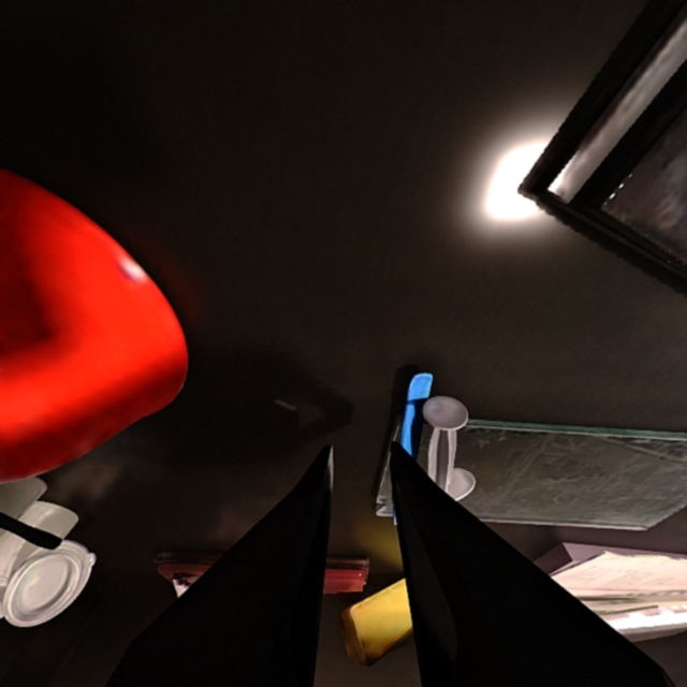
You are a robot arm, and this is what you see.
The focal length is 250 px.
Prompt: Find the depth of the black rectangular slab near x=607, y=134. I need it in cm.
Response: 6.2

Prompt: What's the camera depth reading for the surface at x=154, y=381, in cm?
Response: 9.9

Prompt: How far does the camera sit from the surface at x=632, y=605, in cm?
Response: 21.7

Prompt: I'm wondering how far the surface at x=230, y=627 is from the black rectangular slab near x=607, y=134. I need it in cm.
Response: 12.7

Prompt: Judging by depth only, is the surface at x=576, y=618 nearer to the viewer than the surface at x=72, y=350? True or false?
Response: true

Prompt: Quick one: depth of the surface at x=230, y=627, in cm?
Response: 3.6

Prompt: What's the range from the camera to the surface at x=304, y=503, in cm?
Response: 6.4

